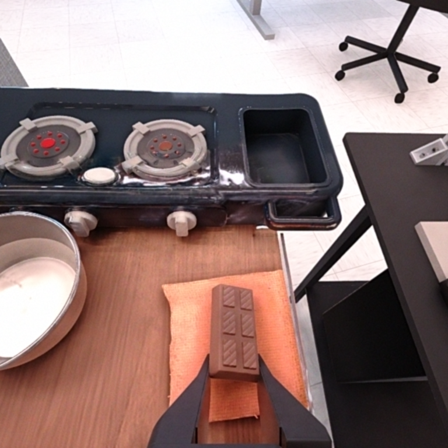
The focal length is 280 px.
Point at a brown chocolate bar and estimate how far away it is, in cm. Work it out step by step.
Pixel: (227, 345)
Edge pixels: (233, 380), (237, 286)
Span in pixels = sqrt((237 - 233)^2 + (380 - 286)^2) = 94 px
True span ≈ 6.6 cm
Distance = focal length * true span / span in pixels = 280 * 6.6 / 94 = 19.7 cm
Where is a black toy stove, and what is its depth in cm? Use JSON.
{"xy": [140, 174], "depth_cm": 25.3}
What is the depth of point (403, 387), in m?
0.691
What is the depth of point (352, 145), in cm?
36.1
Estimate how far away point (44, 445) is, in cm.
18.6
